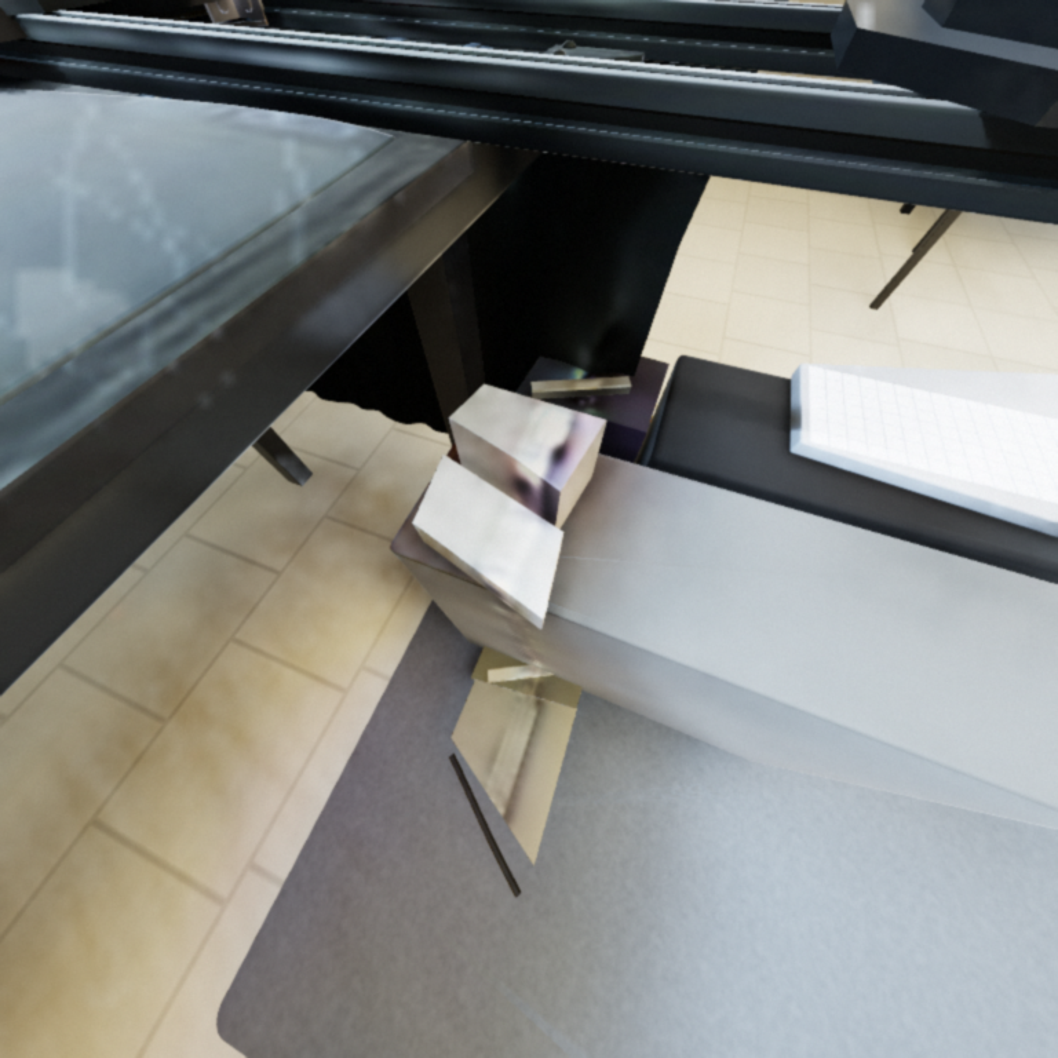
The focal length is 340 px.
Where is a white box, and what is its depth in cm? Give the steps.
Pixel: (504, 543)
Endpoints: (424, 495), (552, 581)
Size in pixels = sqrt((552 - 424)^2 + (581 - 495)^2) = 154 px
True size ≈ 14.0 cm
Distance = focal length * true size / size in pixels = 340 * 14.0 / 154 = 30.9 cm
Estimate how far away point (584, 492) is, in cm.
36.3
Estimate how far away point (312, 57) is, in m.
0.134
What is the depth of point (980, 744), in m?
0.257
